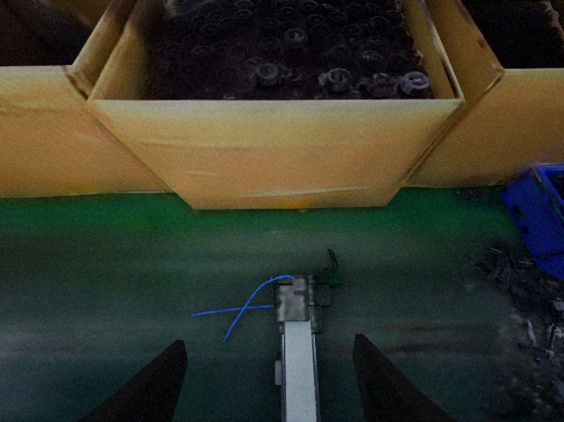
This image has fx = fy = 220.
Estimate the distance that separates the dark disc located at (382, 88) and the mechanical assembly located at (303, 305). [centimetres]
21 cm

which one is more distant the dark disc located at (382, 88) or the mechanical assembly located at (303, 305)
the mechanical assembly

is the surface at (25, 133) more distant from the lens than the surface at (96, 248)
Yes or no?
no

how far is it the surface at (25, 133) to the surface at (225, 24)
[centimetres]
23 cm

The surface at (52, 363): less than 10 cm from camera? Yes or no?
no

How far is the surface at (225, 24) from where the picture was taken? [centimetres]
24 cm

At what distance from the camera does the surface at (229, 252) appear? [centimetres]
29 cm

